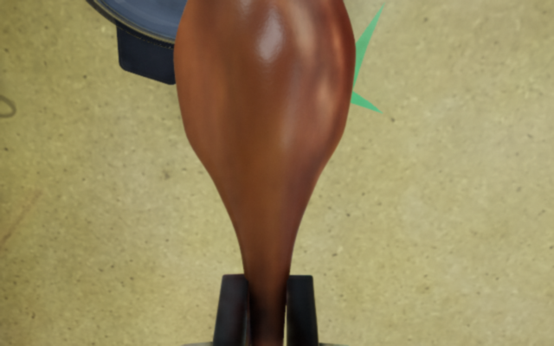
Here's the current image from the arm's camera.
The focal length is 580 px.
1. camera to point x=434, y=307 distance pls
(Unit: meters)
0.362 meters.
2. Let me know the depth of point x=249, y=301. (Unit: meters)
0.153 meters.
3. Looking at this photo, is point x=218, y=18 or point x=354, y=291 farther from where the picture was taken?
Point x=354, y=291.
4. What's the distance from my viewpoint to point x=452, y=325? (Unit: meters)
0.367 meters.
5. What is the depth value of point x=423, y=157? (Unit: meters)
0.326 meters.
